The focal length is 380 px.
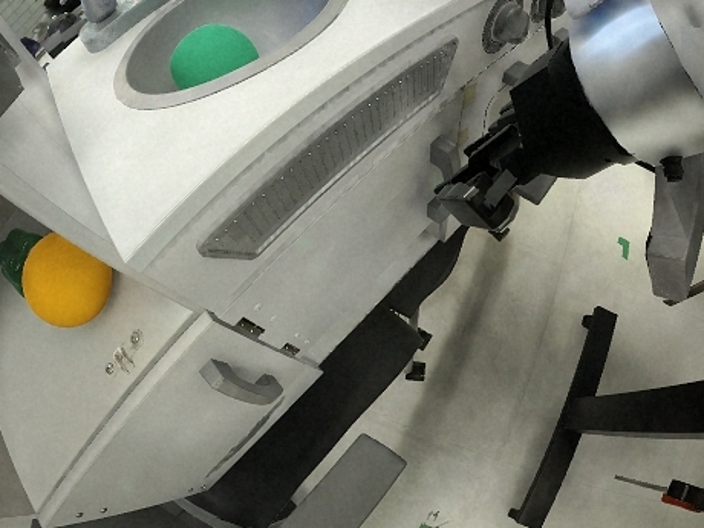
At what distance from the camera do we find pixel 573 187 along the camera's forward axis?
1081 millimetres

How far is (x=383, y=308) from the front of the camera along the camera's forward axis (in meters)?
0.59

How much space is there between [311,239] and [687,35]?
0.749 feet

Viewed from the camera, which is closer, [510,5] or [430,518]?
[510,5]

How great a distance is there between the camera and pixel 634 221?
3.294 ft

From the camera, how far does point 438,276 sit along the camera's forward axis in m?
0.55

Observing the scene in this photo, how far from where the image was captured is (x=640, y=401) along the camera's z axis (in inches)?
19.34

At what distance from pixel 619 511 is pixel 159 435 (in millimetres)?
1129

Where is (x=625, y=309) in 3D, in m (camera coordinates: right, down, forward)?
(0.807, 0.138, 0.908)

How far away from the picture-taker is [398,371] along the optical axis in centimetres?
51.8

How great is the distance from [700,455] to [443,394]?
88.1 cm

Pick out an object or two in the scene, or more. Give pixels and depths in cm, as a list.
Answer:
- oven knob (507, 20): 21.5 cm
- sink basin (290, 14): 24.7 cm
- cabinet door (237, 387): 25.1 cm

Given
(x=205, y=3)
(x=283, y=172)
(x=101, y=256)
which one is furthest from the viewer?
(x=205, y=3)

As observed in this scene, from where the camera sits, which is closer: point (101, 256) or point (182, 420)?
point (101, 256)

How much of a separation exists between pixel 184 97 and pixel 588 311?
1100 mm

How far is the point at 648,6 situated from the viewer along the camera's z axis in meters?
0.08

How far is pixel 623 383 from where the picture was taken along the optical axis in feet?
2.73

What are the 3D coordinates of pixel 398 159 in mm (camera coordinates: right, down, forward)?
(33, -75, 262)
